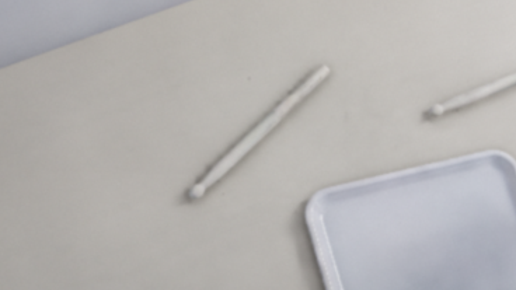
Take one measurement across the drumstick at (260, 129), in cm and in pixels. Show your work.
Actual size ≈ 22.7 cm
Endpoints: (190, 196), (327, 67)
Size in pixels = √((327 − 190)² + (196 − 67)²) = 188 px
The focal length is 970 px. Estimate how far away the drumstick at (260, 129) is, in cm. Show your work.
Distance = focal length × actual size / size in pixels = 970 × 22.7 / 188 = 117.1 cm
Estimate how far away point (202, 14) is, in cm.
118.5
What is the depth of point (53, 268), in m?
1.046
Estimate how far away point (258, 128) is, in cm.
112.4
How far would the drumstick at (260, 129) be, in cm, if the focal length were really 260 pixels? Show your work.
Distance = focal length × actual size / size in pixels = 260 × 22.7 / 188 = 31.4 cm
